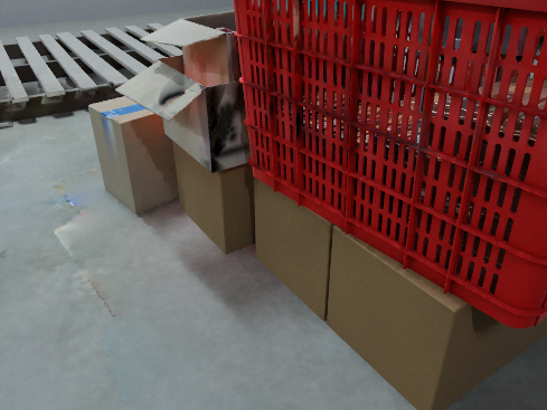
[request] Now determine: the cardboard carton at pixel (218, 148) or the wooden pallet at pixel (90, 64), which is farther from the camera?
[reply] The wooden pallet
[request] Let me know the depth of point (305, 29).
[reply] Approximately 0.675 meters
[request] point (81, 47) or point (536, 295) nearer to camera
[reply] Point (536, 295)
[request] does point (540, 256) sit closer to the lens than point (332, 62) does
[reply] Yes
[request] Estimate how far from the lens point (453, 148) is.
[reply] Approximately 0.559 meters
[request] Say the depth of point (360, 34).
[reply] Approximately 0.602 meters
[request] How much distance lies between the cardboard carton at pixel (218, 148) and point (305, 29), point to point?
[reply] Approximately 0.336 meters
[request] Quick check: how far is the wooden pallet at pixel (90, 64) from point (360, 34)?
[reply] Approximately 1.914 meters
